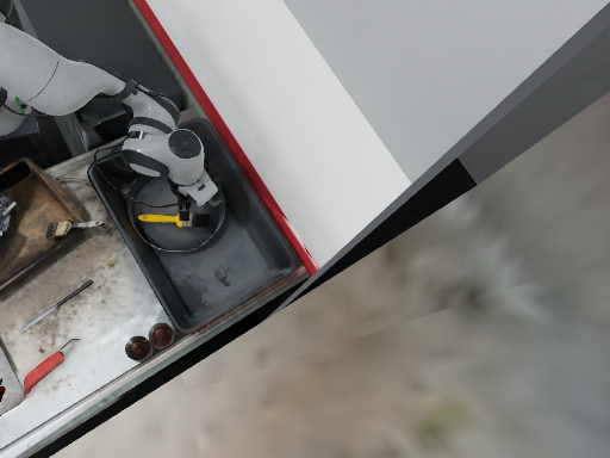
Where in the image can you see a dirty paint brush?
[66, 227]

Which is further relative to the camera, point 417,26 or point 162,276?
point 162,276

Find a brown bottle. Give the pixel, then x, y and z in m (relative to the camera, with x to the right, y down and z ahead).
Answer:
(142, 356), at (-0.417, 0.325, 1.241)

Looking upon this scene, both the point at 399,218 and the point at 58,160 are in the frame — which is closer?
the point at 58,160

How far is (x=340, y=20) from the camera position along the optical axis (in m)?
0.753

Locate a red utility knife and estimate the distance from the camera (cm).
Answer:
[60,359], 129.3 cm

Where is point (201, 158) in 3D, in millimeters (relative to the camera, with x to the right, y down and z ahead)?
(-230, -158, 1081)

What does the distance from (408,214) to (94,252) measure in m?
1.791

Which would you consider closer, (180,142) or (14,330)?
(180,142)

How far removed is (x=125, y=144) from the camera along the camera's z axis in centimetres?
106.3

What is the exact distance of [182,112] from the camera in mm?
1611

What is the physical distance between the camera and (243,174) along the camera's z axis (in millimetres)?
1457

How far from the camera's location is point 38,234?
4.550ft

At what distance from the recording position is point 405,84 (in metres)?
0.697

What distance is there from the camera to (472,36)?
0.564m

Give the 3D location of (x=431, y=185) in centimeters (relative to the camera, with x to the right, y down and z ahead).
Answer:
(74.3, -25.5, 283.5)

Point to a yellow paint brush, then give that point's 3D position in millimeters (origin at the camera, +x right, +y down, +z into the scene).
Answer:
[200,217], at (-322, -35, 1496)

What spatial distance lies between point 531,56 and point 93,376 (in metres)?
1.280

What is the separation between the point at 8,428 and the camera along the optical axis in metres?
1.231

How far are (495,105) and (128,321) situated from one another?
3.784 feet

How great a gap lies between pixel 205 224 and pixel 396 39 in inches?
37.96
